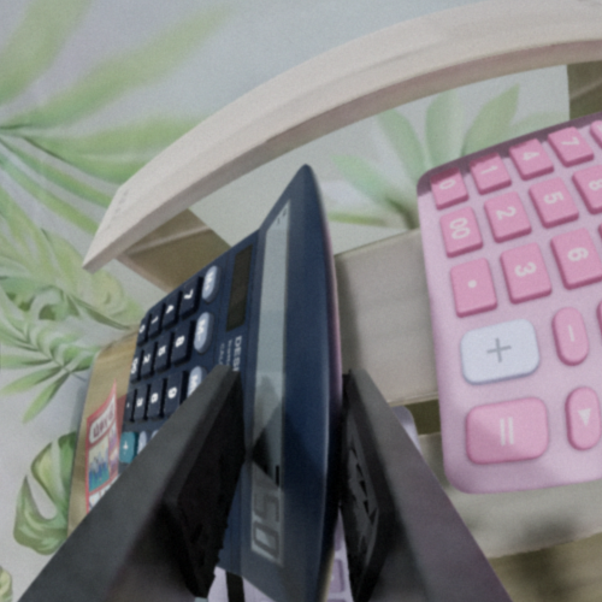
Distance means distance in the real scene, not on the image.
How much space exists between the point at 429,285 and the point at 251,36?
169 mm

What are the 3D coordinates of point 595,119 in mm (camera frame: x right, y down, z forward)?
(109, -70, 73)

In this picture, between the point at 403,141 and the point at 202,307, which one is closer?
the point at 202,307

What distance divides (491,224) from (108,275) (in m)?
0.341

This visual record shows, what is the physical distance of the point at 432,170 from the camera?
119 millimetres

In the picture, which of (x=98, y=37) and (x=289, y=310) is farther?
(x=98, y=37)

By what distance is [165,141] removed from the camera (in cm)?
20.3

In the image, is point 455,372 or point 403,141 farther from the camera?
point 403,141

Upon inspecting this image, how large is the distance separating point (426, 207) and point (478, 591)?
11.8cm

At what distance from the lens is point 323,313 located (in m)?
0.063

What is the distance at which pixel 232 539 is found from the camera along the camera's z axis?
0.230 feet

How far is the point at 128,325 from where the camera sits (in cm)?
40.4

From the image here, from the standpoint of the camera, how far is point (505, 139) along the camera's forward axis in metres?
0.177

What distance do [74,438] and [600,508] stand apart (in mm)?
637

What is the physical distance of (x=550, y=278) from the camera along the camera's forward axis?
0.241ft

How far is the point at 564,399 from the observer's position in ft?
0.196

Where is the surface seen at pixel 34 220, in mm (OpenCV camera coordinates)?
(-250, -79, 231)
